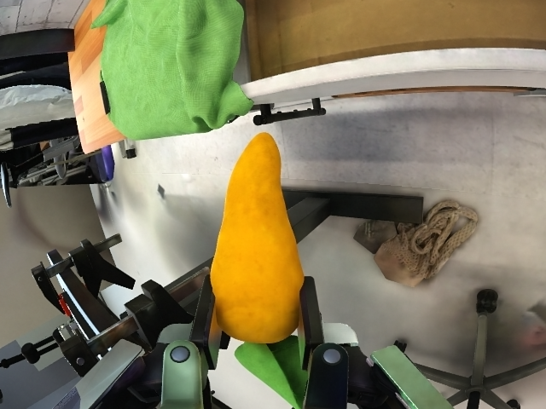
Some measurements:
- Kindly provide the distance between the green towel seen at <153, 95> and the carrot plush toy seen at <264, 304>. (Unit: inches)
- Approximately 9.3 in.
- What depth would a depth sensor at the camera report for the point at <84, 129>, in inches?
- Approximately 16.4 in.
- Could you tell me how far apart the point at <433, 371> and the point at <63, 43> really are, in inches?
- Approximately 50.5 in.
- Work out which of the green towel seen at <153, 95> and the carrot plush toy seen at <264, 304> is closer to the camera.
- The carrot plush toy.
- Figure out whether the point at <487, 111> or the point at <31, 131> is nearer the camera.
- The point at <487, 111>.
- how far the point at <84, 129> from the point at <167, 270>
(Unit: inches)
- Approximately 58.1 in.
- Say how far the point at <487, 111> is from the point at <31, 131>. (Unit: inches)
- Approximately 53.8 in.
